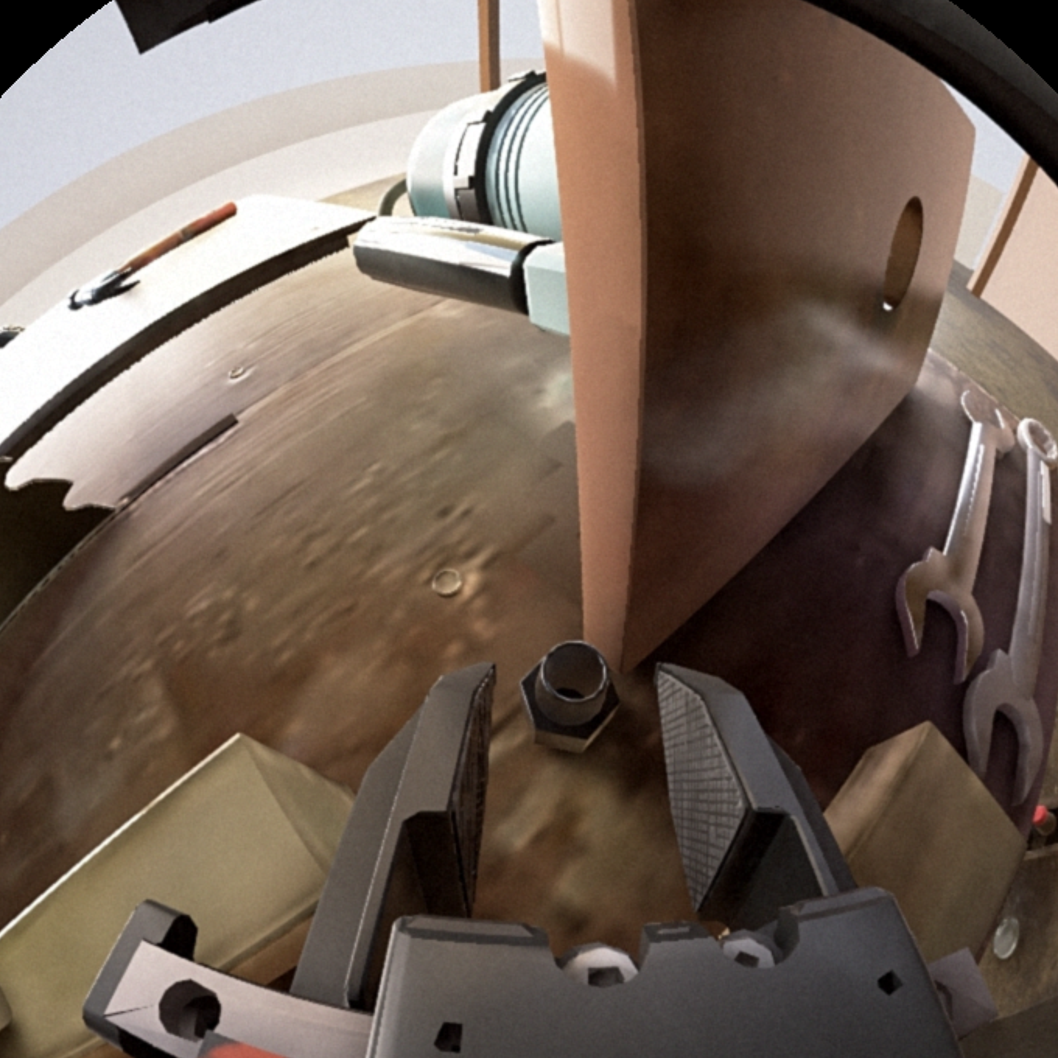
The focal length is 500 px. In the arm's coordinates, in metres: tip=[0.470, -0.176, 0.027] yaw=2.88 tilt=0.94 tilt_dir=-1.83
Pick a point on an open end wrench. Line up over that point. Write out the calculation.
Open end wrench: pixel (949, 573)
Going straight down, the gripper lands at: (572, 702)
Offset right in the picture ~ 0.151 m
Offset up in the picture ~ 0.046 m
Picture right, in the arm's axes = (cos(yaw), sin(yaw)) = (cos(2.88), sin(2.88)) = (-0.966, 0.259)
Picture up, in the arm's axes = (-sin(yaw), cos(yaw)) = (-0.259, -0.966)
Move = offset right * picture right + offset up * picture up = 0.151 * (-0.966, 0.259) + 0.046 * (-0.259, -0.966) = (-0.158, -0.005) m
Target = tip + move = (0.470, -0.176) + (-0.158, -0.005) = (0.312, -0.181) m
Distance to move = sqrt((-0.158)**2 + (-0.005)**2) = 0.158 m
Lined up to begin with (within 0.02 m)? 0.158 >= 0.02, so no
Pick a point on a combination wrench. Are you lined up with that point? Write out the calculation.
Combination wrench: pixel (1001, 690)
Going straight down, the gripper lands at: (572, 702)
Offset right in the picture ~ 0.162 m
Offset up in the picture ~ -0.004 m
Picture right, in the arm's axes = (cos(yaw), sin(yaw)) = (cos(2.88), sin(2.88)) = (-0.966, 0.259)
Picture up, in the arm's axes = (-sin(yaw), cos(yaw)) = (-0.259, -0.966)
Move = offset right * picture right + offset up * picture up = 0.162 * (-0.966, 0.259) + (-0.004) * (-0.259, -0.966) = (-0.155, 0.046) m
Target = tip + move = (0.470, -0.176) + (-0.155, 0.046) = (0.315, -0.130) m
Distance to move = sqrt((-0.155)**2 + 0.046**2) = 0.162 m
Lined up (within 0.02 m)? 0.162 >= 0.02, so no
